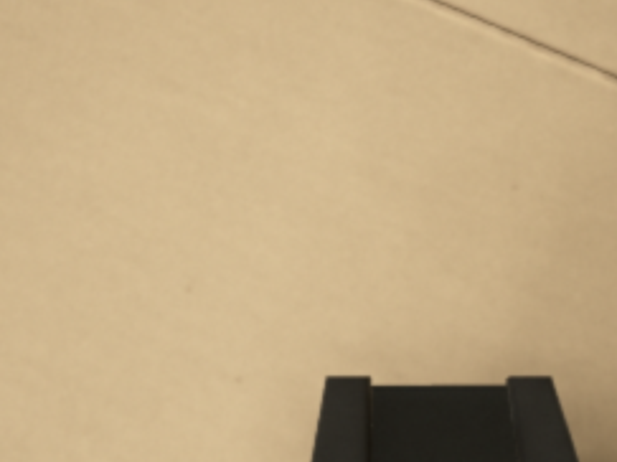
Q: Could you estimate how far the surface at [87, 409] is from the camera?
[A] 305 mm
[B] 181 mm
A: B
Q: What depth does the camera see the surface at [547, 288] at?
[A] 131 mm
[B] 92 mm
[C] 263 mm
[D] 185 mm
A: D
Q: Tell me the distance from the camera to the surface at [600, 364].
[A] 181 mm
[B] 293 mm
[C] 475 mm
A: A
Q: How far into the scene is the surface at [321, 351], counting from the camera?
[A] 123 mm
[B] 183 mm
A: B
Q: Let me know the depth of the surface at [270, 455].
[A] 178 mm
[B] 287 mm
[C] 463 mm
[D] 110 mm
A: A
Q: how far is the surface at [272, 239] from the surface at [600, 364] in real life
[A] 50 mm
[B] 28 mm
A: A
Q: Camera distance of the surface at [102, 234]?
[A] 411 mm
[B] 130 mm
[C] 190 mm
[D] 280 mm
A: C
